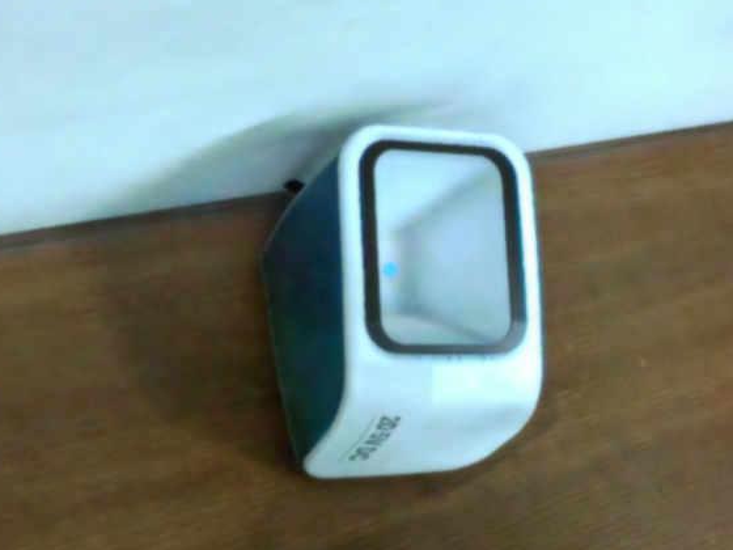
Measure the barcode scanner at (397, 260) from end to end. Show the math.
Actual size ≈ 13.6 cm
Opposite edges: (389, 125), (412, 472)
Size in the image = √((412 − 389)² + (472 − 125)²) = 348 px
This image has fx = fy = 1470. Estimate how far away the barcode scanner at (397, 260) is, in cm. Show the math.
Distance = focal length × actual size / size in the image = 1470 × 13.6 / 348 = 57.4 cm
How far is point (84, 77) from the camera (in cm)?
47.2
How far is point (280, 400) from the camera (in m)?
0.579
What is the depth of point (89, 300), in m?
0.562
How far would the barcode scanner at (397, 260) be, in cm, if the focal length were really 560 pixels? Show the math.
Distance = focal length × actual size / size in the image = 560 × 13.6 / 348 = 21.9 cm
